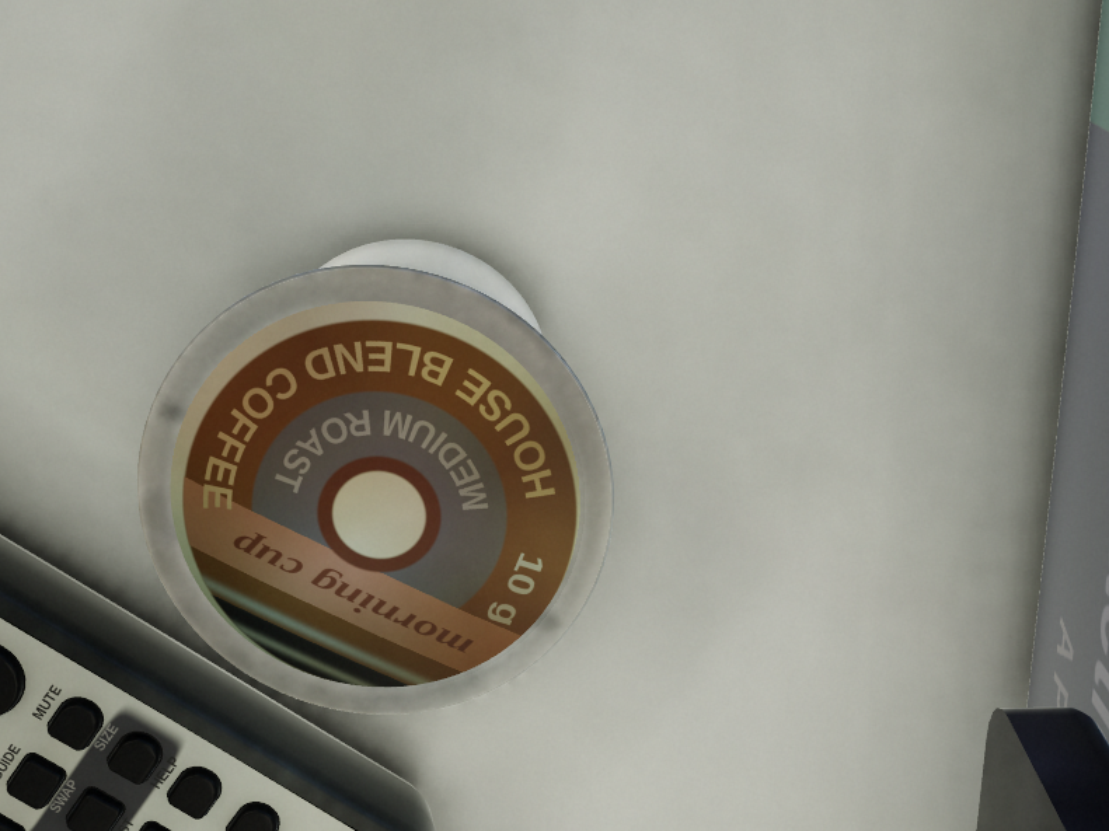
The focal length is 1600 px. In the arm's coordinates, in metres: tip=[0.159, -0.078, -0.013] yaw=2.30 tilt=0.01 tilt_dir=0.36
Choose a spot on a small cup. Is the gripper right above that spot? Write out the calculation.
Small cup: pixel (355, 416)
Where the gripper would land: (460, 533)
Error right in the image ≈ -0.011 m
Error up in the image ≈ 0.012 m
Image right, in the arm's axes = (cos(yaw), sin(yaw)) = (cos(2.30), sin(2.30)) = (-0.666, 0.746)
Image up, in the arm's axes = (-sin(yaw), cos(yaw)) = (-0.746, -0.666)
Move = error right × image right + error up × image up = -0.011 × (-0.666, 0.746) + 0.012 × (-0.746, -0.666) = (-0.002, -0.016) m
New position = tip + move = (0.159, -0.078) + (-0.002, -0.016) = (0.157, -0.094) m
Distance to move = √((-0.002)² + (-0.016)²) = 0.016 m
Lined up (within 0.02 m)? 0.016 < 0.02, so yes
